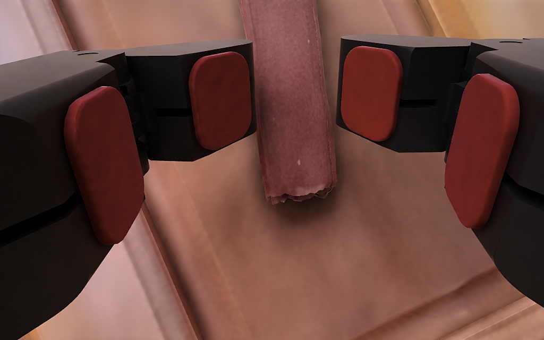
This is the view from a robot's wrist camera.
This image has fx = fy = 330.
- Give me the range from the camera to the spot at <173, 231>. In centimetres, please. No need to be exact. Answer in JSON.
- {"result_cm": 18}
- Estimate depth: the spot at <70, 318>. In centimetres, please. No need to be exact. Answer in JSON.
- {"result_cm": 16}
- How far from the camera would you say the spot at <47, 11> is? In centimetres, please. No need to be exact. Answer in JSON.
- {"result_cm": 18}
- Work out how far the spot at <494, 126> is from the spot at <70, 318>. In centimetres, please. No need to be exact. Answer in JSON.
- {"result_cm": 19}
